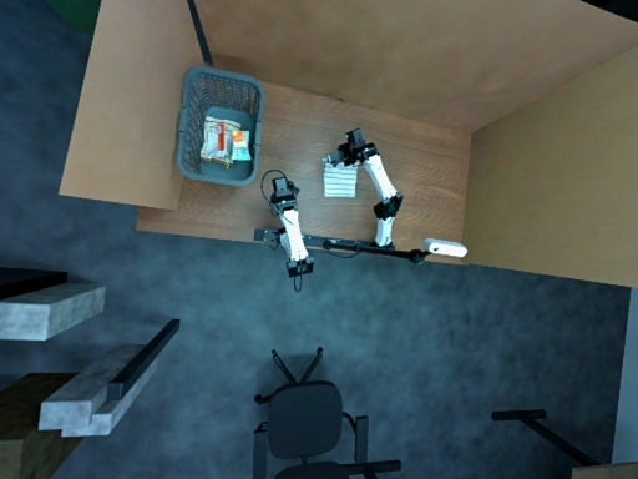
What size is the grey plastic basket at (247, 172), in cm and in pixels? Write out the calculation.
Physical size ≈ 43.5 cm
Opposite edges: (214, 183), (226, 71)
Size in the image = √((226 - 214)² + (183 - 71)²) = 113 px
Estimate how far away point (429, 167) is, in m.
1.556
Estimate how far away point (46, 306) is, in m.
1.337
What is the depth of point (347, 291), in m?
2.244
